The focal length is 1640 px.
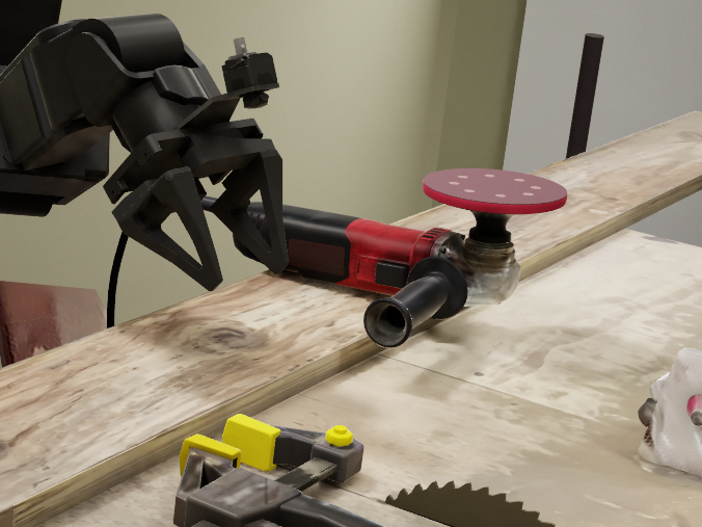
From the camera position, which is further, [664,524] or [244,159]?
[244,159]

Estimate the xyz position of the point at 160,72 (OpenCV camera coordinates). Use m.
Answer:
(-0.128, -0.128, 1.097)

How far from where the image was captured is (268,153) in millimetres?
1116

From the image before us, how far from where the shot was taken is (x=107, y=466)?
3.195 ft

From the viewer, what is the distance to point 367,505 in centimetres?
100.3

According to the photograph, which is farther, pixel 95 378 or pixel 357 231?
pixel 357 231

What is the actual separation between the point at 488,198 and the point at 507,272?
0.071m

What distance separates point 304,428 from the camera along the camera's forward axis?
1108 millimetres

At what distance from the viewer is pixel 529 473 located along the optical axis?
3.540 ft

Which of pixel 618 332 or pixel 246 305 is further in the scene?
pixel 618 332

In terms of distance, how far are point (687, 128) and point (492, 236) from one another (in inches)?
39.13

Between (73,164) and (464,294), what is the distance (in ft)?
1.077

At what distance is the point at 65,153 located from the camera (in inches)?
49.21

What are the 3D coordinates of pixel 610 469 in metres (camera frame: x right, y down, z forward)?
(0.174, 0.138, 1.102)

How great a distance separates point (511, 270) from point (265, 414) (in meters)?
0.265

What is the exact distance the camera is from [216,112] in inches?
42.78

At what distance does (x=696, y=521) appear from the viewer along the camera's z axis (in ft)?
3.402
